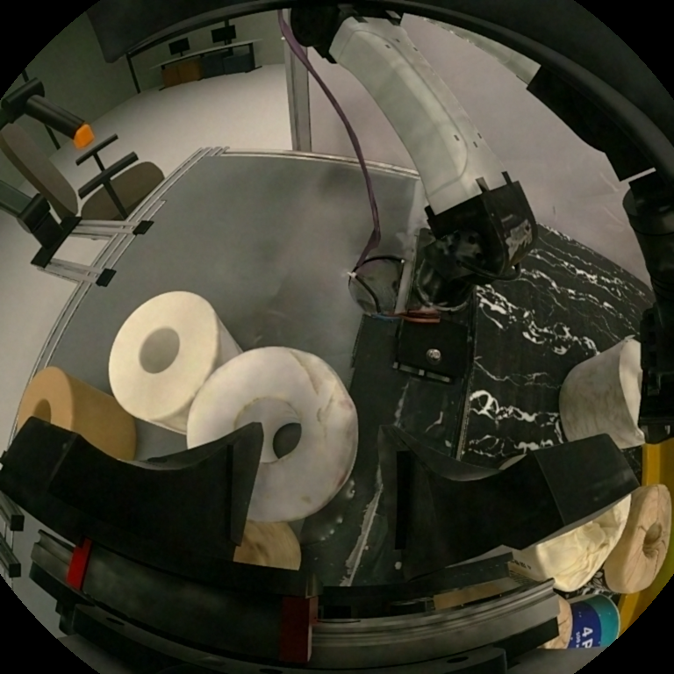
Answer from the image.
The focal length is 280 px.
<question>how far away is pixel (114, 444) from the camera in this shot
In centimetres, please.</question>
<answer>20.2</answer>
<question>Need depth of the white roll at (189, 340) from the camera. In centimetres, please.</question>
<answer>18.4</answer>
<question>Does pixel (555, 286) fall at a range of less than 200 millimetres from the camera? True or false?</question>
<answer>false</answer>
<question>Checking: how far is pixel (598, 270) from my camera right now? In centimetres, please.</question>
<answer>37.1</answer>
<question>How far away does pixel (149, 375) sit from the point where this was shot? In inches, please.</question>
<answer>6.7</answer>
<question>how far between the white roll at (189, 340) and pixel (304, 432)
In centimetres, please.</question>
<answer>10.5</answer>
